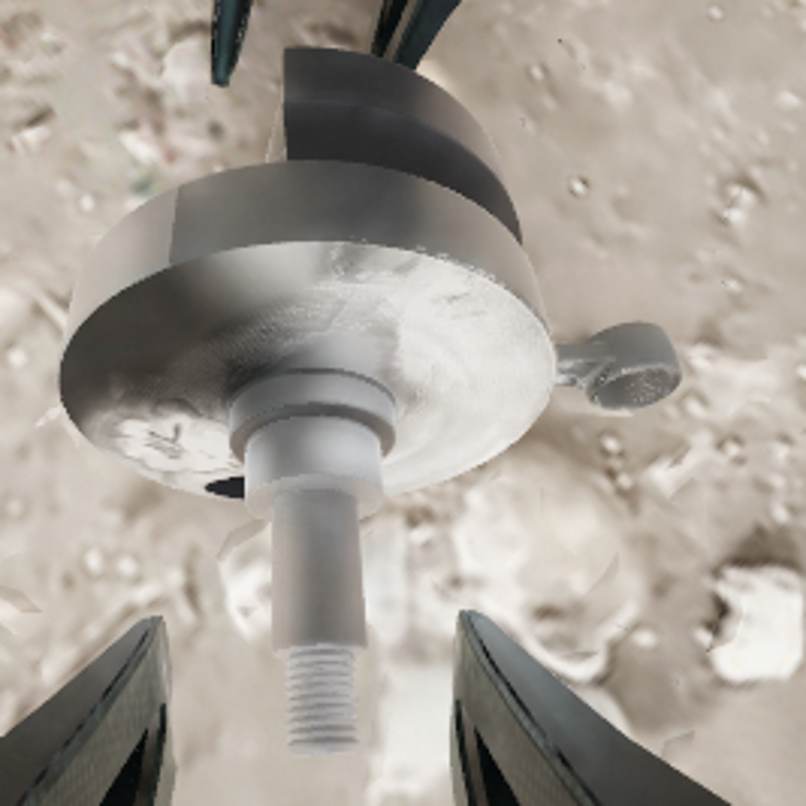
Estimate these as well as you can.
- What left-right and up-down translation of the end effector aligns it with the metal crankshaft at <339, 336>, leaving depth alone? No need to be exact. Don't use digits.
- Right: one centimetre, up: four centimetres.
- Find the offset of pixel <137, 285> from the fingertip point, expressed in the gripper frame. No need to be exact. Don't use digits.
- Left: two centimetres, up: five centimetres, forward: two centimetres.
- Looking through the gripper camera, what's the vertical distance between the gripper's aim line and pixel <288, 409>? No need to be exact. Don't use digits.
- Up: three centimetres.
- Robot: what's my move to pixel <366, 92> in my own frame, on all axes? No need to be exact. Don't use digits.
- Right: one centimetre, up: eight centimetres, forward: five centimetres.
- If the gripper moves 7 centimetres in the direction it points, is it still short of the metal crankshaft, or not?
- Nope.
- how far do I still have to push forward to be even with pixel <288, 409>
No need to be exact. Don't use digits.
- Three centimetres.
